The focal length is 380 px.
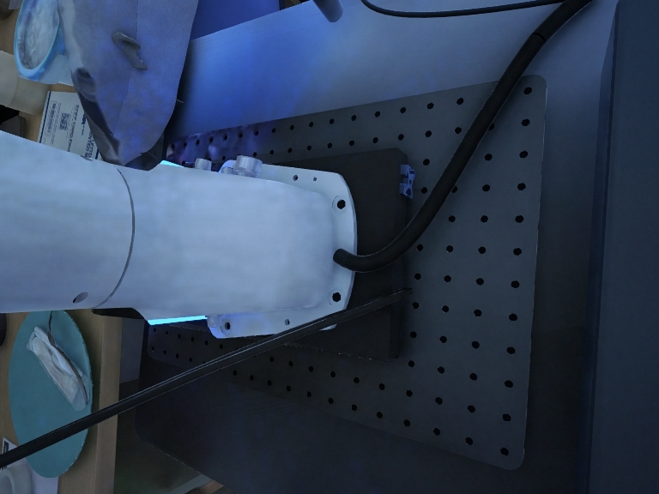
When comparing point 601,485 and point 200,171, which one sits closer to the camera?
point 601,485

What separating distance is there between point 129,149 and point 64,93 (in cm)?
31.4

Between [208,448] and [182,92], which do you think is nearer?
[208,448]

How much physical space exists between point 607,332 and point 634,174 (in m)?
0.08

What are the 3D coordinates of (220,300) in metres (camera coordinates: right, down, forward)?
(-0.083, 0.041, 0.288)

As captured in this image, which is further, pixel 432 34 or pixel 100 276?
pixel 432 34

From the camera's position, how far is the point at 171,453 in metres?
0.48

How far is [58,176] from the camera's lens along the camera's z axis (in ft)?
0.73

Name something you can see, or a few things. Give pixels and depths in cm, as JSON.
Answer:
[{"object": "wrapped white napkin", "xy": [53, 361], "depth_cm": 60.1}, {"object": "black cord", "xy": [521, 62], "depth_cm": 27.8}]

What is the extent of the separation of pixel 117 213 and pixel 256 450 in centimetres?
30.1

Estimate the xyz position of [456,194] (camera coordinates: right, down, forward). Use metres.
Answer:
(0.104, -0.043, 0.309)

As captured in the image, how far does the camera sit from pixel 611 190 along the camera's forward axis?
194mm

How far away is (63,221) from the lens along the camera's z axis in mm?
218

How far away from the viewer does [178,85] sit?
53.0 centimetres

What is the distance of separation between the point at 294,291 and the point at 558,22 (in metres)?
0.28

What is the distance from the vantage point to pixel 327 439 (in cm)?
36.8

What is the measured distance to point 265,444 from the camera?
1.332ft

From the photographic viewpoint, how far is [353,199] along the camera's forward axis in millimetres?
323
